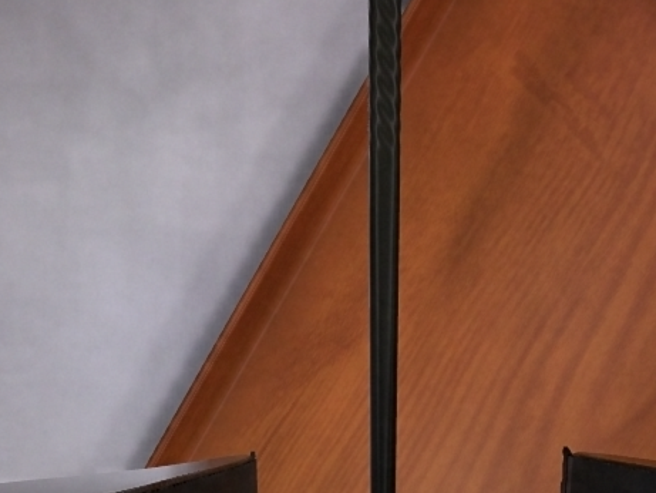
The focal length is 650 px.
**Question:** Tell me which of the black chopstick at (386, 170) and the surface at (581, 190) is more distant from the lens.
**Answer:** The surface at (581, 190) is deeper.

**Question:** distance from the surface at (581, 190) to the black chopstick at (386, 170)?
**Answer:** Best guess: 113 mm.

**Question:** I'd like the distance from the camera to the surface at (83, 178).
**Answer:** I'd say 210 mm.

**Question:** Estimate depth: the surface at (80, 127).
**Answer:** It's 208 mm away.

